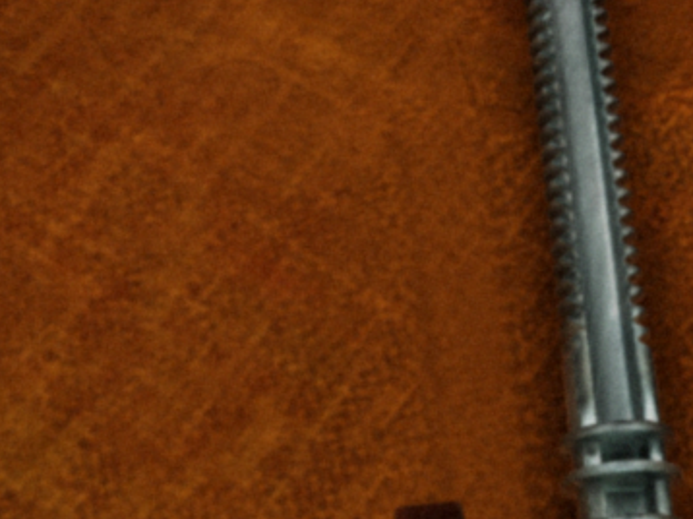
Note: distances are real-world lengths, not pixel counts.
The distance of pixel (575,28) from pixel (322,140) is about 4.2 centimetres.
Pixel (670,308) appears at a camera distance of 22.0 centimetres.
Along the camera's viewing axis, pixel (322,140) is 23.3 centimetres out.
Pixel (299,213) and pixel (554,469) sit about 5.4 centimetres from each other.
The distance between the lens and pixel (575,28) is 23.1 centimetres.
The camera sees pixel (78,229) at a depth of 22.8 centimetres.
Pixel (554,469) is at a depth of 21.1 centimetres.
